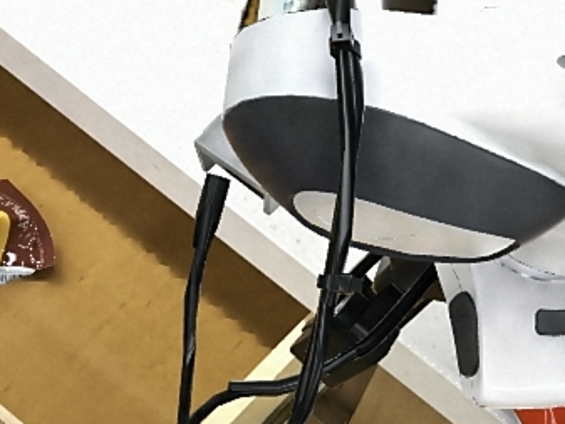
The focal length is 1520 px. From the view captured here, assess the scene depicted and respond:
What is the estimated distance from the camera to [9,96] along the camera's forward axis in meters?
1.10

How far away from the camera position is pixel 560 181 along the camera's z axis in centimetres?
45.4

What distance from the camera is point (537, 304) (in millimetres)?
551

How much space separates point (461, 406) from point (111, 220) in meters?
0.31

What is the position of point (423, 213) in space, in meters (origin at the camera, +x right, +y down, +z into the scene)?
(0.042, 0.000, 0.448)

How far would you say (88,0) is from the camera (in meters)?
0.97

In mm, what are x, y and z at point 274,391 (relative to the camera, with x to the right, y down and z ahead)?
(-3, 68, 574)

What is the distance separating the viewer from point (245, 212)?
901 millimetres

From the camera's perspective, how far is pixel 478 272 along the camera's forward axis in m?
0.55

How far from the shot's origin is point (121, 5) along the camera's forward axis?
0.97 metres

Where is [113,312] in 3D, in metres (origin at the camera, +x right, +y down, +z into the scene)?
(-0.113, 0.068, 1.023)

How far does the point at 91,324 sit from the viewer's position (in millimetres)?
1015

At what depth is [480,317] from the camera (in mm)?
547
